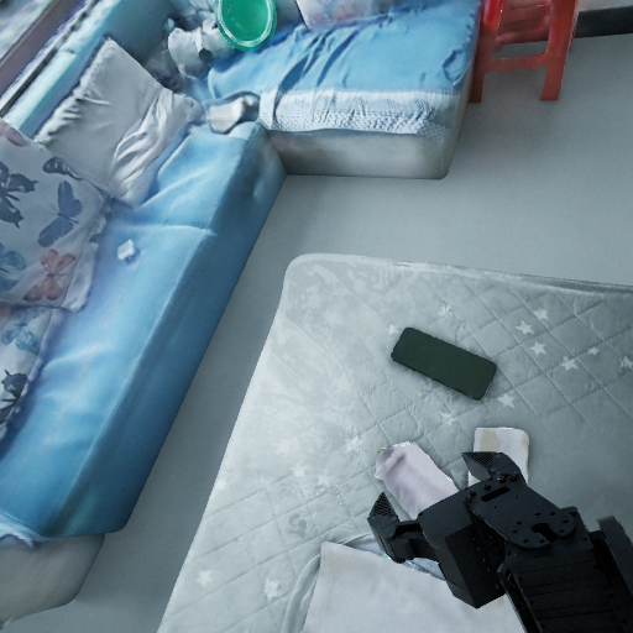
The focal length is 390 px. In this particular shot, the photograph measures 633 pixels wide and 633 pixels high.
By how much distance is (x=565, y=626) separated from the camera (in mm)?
192

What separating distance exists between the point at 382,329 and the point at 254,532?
0.393m

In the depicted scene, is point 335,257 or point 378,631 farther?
point 335,257

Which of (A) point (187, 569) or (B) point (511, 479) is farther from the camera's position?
(A) point (187, 569)

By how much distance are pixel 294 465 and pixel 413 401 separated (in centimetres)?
22.1

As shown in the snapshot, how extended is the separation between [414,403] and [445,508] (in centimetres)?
30.3

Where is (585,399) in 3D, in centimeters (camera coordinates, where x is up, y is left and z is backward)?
(-12.0, -38.5, -55.3)

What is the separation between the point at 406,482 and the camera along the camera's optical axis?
0.547 metres

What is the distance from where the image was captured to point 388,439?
60.9cm

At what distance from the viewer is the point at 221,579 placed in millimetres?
593

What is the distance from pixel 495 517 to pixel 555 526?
40mm

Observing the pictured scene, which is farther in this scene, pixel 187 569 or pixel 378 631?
pixel 187 569

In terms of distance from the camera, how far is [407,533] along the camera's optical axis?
0.347 metres

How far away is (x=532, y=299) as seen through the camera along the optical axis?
0.636m

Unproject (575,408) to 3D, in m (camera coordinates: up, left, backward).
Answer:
(-0.132, -0.370, -0.552)

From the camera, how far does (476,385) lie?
59.4 cm

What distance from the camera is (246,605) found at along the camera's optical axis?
0.568 metres
